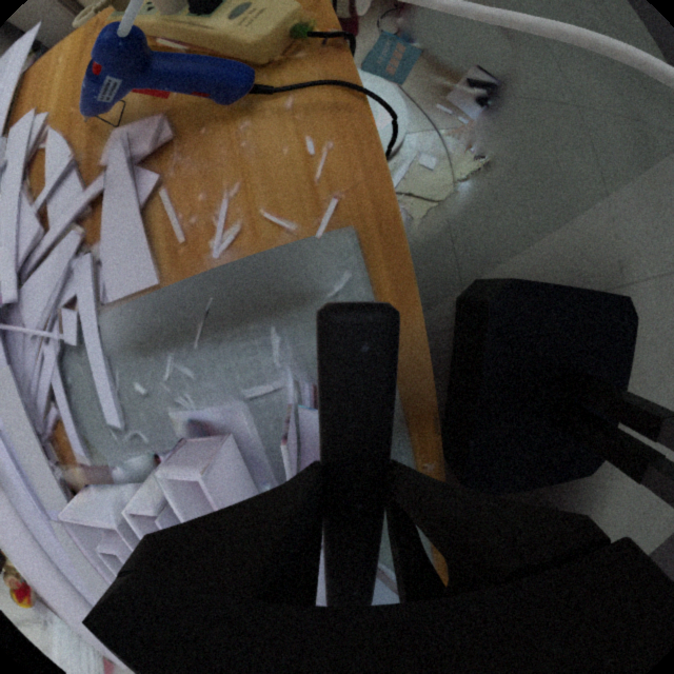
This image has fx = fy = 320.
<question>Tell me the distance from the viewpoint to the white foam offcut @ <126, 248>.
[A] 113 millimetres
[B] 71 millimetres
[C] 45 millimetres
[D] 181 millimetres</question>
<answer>[D]</answer>
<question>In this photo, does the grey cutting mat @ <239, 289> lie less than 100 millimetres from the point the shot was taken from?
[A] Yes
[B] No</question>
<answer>[B]</answer>
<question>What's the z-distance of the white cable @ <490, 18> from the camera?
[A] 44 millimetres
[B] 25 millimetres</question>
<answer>[A]</answer>
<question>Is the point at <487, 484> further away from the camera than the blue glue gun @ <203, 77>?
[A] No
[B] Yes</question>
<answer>[B]</answer>
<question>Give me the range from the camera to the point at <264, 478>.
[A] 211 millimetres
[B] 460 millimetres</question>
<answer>[A]</answer>
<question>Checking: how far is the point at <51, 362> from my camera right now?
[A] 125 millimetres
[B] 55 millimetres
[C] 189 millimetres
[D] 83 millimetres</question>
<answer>[C]</answer>
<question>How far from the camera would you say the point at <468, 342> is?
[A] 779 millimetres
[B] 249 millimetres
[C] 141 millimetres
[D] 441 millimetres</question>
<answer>[A]</answer>
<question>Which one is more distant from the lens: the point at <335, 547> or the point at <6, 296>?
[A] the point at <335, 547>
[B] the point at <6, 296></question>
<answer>[B]</answer>
